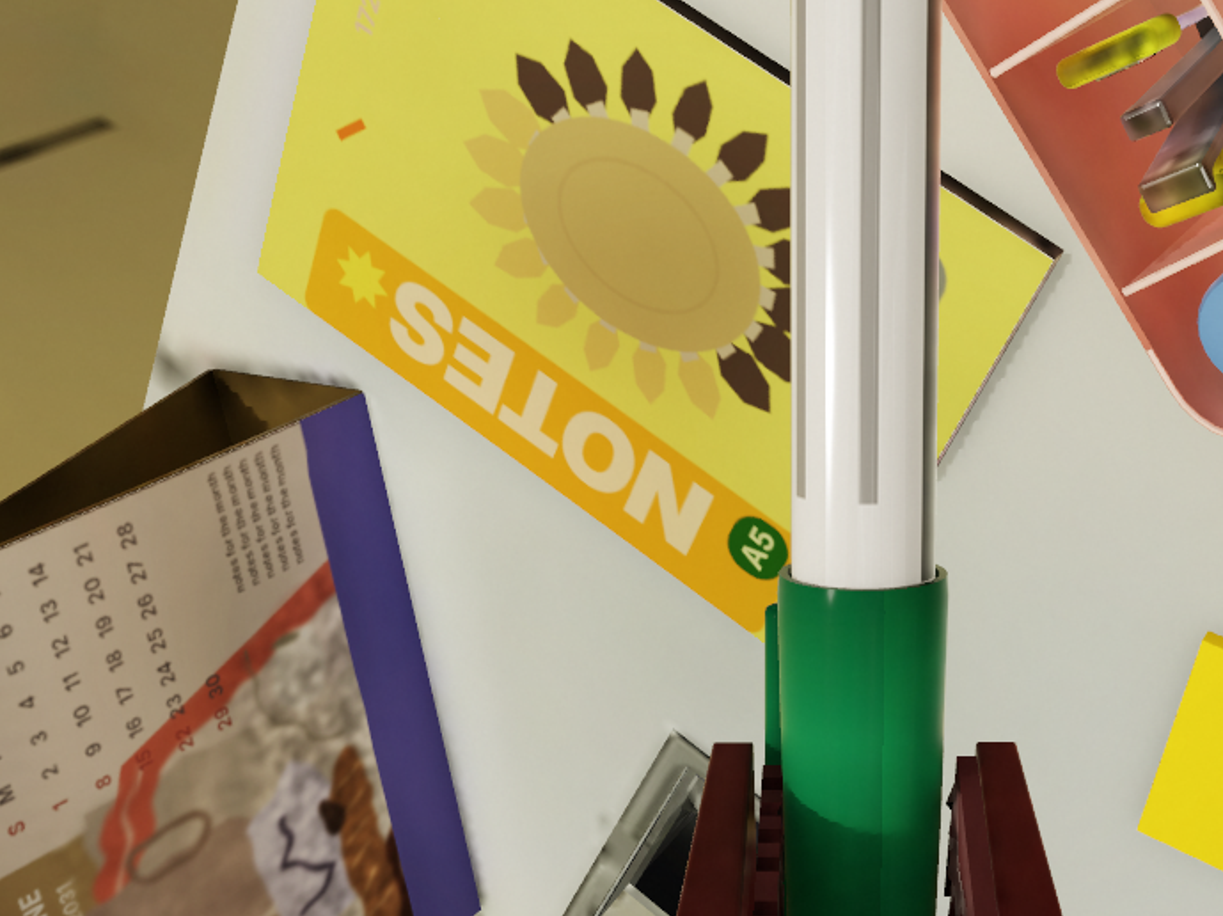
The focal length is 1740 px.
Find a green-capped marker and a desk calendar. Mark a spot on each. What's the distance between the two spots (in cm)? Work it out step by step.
Green-capped marker: pixel (888, 292), depth ≈ 15.3 cm
Desk calendar: pixel (272, 821), depth ≈ 62.2 cm
Difference across the image ≈ 25.1 cm
Depth difference = 62.2 - 15.3 = 46.9 cm
Straight-line distance = √(difference across the image² + depth difference²) = √(25.1² + 46.9²) = 53.2 cm
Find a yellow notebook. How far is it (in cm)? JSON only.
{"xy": [568, 165], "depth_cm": 51.8}
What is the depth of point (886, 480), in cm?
15.6
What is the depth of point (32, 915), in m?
0.56
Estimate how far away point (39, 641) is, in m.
0.54
